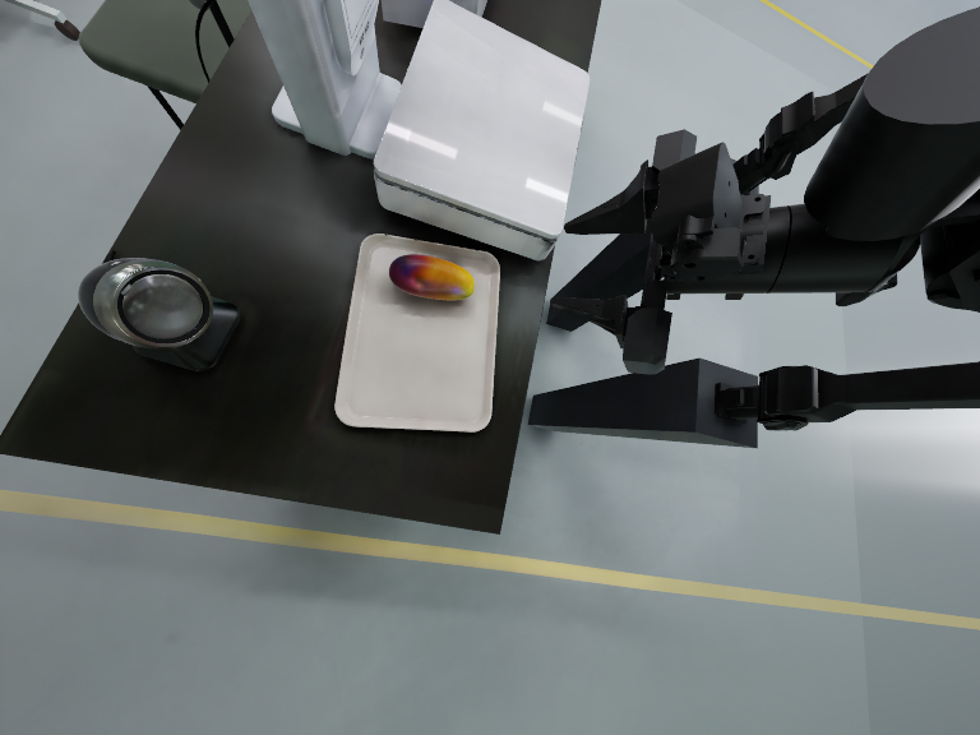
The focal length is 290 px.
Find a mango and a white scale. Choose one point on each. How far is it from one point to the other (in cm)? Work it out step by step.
Mango: at (440, 285), depth ≈ 44.1 cm
White scale: at (514, 129), depth ≈ 47.5 cm
Difference across the image ≈ 29.0 cm
Depth difference = 47.5 - 44.1 = 3.4 cm
Distance = √(difference across the image² + depth difference²) = √(29.0² + 3.4²) = 29.2 cm
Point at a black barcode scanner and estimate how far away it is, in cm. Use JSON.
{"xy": [134, 292], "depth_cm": 28.8}
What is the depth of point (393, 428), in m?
0.427
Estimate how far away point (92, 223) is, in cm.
108.2
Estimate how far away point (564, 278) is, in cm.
151.2
